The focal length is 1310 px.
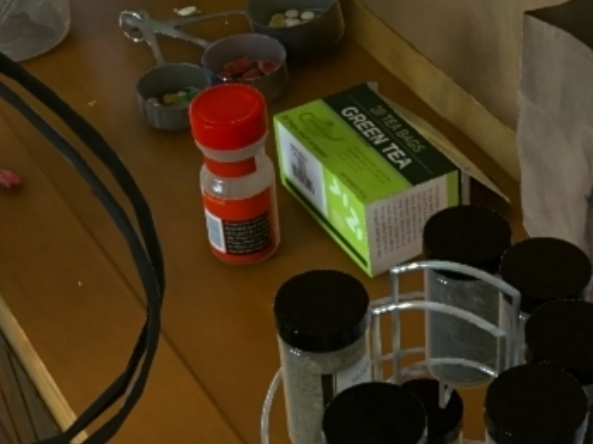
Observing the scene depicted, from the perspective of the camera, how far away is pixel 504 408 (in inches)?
21.78

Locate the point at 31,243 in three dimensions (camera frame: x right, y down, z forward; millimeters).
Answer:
(-199, 16, 1024)

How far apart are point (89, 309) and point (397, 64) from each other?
1.162ft

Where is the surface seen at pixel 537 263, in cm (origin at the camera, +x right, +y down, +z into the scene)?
(11.6, 2.0, 62.1)

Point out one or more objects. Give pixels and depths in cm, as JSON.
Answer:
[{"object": "green box", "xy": [390, 190], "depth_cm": 92.8}]

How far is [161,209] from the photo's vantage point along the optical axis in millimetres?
1041

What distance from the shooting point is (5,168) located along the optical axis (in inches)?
43.17

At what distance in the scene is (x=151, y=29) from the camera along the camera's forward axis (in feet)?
3.861

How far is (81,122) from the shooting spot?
0.437m

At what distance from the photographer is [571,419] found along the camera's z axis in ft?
1.791

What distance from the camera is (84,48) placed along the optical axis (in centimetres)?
122.0

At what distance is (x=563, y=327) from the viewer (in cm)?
58.7
